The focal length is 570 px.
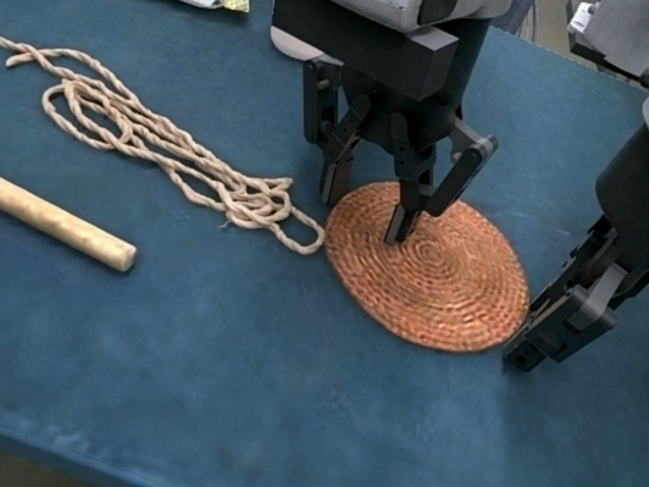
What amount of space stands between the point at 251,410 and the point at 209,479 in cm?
4.0

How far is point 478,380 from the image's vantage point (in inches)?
14.10

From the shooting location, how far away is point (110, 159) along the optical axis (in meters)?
0.399

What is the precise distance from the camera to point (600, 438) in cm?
35.4

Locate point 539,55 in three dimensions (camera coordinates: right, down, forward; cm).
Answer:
(29.3, -25.6, 75.5)

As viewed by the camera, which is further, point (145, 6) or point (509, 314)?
point (145, 6)

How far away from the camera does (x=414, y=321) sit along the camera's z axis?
1.212 feet

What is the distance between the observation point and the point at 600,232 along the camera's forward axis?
1.093 feet

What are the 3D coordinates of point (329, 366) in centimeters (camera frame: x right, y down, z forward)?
(0.4, 7.1, 33.5)

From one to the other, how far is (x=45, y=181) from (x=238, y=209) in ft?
0.396

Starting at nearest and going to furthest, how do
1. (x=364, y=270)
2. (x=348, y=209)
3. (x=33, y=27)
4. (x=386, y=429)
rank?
(x=386, y=429) → (x=364, y=270) → (x=348, y=209) → (x=33, y=27)

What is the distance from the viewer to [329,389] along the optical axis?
32.5 cm

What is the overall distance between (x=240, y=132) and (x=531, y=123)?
334 millimetres

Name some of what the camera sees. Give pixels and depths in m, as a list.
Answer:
- light wooden stick (125, 253): 0.330 m
- beige twisted rope (183, 139): 0.427 m

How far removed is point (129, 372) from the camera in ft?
0.987

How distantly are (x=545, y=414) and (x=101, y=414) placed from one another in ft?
0.841

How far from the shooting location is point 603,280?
0.287 metres

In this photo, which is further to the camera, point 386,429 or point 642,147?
point 386,429
